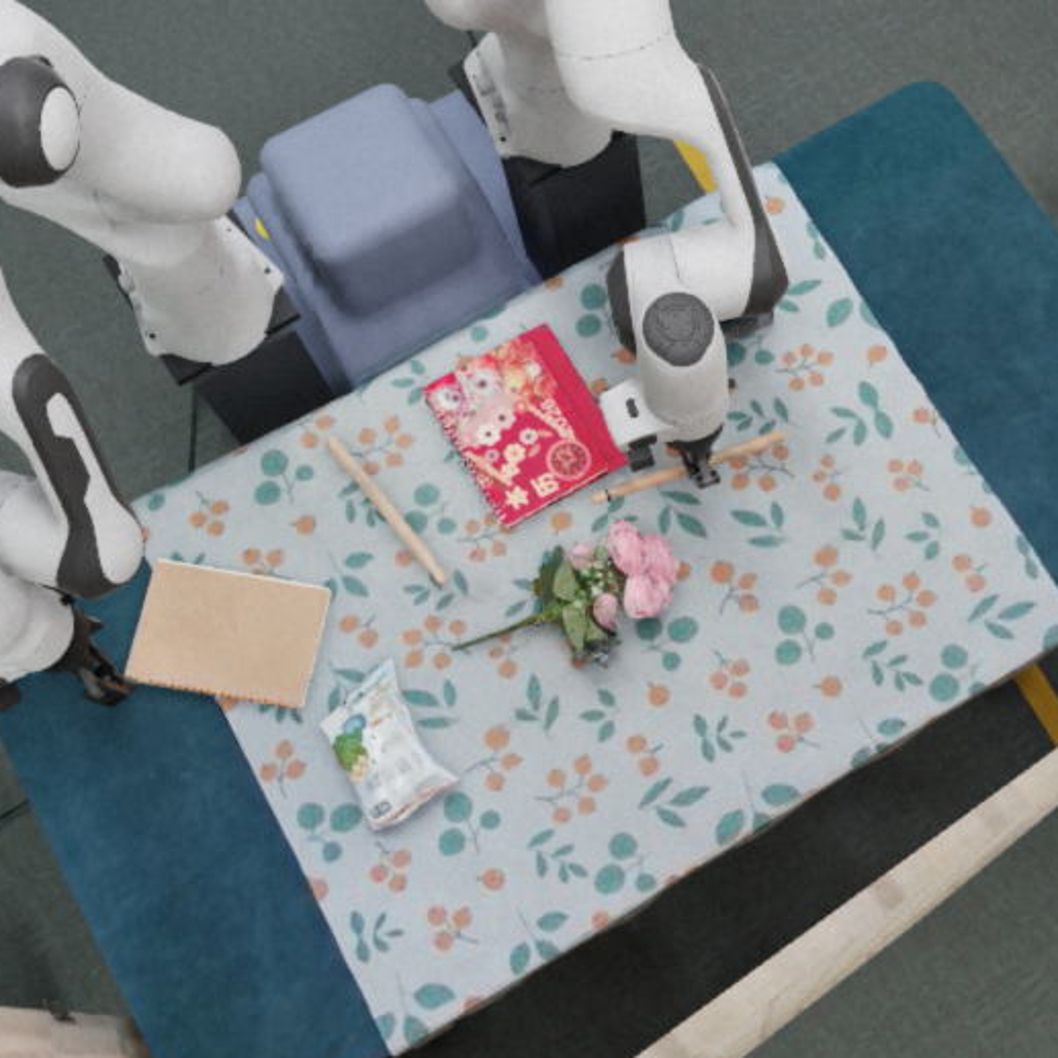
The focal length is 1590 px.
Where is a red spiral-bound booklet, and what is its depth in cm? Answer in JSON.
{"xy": [561, 432], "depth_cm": 191.2}
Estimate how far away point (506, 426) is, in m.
1.915
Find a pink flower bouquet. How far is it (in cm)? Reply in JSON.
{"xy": [590, 596], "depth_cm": 184.0}
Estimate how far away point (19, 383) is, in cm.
136.7
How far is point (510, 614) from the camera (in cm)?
185.9
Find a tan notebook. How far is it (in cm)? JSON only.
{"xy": [248, 619], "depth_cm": 184.7}
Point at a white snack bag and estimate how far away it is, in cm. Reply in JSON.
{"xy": [381, 780], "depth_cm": 177.0}
